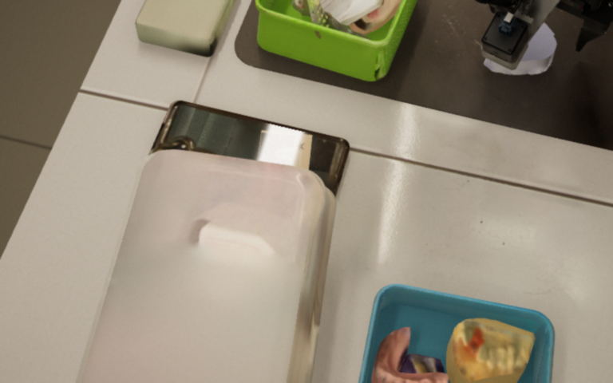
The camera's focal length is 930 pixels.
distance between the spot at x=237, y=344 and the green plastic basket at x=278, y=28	362 millimeters
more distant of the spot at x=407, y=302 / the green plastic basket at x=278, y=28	the green plastic basket at x=278, y=28
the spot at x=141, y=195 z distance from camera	697 millimeters
